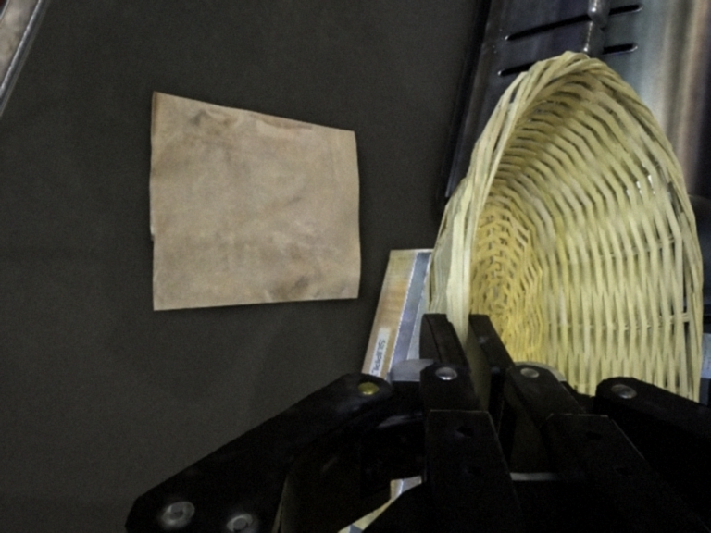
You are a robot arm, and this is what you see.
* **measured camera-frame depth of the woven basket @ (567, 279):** 26.6 centimeters.
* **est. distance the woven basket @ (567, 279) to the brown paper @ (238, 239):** 20.2 centimeters.
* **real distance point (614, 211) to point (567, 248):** 2.7 centimeters.
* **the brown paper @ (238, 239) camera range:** 36.1 centimeters.
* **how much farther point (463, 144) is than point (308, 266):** 8.4 centimeters.
